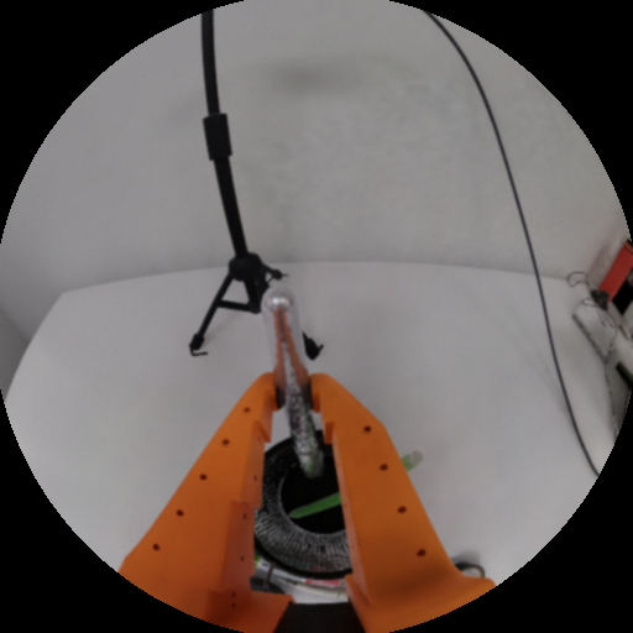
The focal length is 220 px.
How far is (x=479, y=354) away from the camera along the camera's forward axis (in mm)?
251

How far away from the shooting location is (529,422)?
17.2 cm

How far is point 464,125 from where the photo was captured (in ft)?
0.628

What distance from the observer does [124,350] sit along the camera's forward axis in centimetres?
26.6

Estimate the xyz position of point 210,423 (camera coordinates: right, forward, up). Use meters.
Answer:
(-0.115, 0.205, -0.116)

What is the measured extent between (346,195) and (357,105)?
14.2 cm

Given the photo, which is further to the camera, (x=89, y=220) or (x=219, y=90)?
(x=89, y=220)

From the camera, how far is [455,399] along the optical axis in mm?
213

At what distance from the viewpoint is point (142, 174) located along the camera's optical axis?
24.0 centimetres

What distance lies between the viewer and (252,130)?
22.2 centimetres

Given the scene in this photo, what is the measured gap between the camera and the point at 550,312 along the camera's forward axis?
0.297 m

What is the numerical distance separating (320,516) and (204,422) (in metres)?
0.154

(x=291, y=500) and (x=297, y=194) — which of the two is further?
(x=297, y=194)

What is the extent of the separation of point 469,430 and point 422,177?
1.148 feet

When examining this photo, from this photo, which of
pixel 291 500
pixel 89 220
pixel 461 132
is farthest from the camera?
pixel 89 220

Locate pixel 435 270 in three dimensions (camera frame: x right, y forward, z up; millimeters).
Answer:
(227, 378, 88)

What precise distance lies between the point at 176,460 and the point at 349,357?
0.234m
